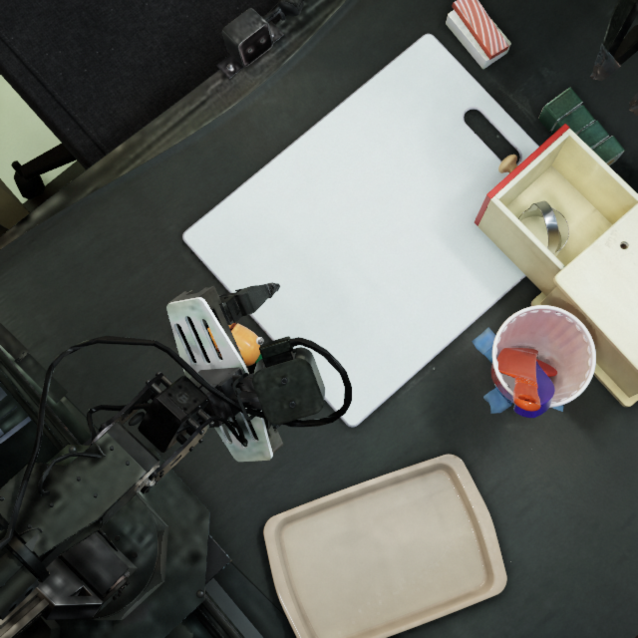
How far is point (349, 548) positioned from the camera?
1.148 m

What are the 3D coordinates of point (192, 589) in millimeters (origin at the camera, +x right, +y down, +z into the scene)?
(-122, 262, 1092)

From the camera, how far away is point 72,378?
1181 millimetres

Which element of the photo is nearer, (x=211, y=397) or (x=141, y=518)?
(x=211, y=397)

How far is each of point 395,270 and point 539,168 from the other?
18.5cm

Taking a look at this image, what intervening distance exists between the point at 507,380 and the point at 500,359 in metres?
0.067

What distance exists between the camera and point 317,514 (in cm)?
115.5

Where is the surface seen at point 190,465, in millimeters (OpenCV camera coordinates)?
(-132, 151, 1165)

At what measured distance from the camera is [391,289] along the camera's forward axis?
3.952 ft

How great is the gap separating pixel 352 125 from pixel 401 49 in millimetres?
109

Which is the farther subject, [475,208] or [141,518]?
[475,208]

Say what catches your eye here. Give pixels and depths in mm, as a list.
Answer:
- metal cookie cutter [543,210]: 1145 mm
- pinkish brown tray [355,573]: 1142 mm
- red toy knife [516,365]: 1119 mm
- toy salmon slice [479,17]: 1244 mm

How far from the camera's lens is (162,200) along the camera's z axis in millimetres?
1225

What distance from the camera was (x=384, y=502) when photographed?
1.159m

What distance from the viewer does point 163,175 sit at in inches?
48.46

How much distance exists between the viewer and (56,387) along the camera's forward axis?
117.8cm

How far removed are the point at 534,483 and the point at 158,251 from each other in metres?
0.467
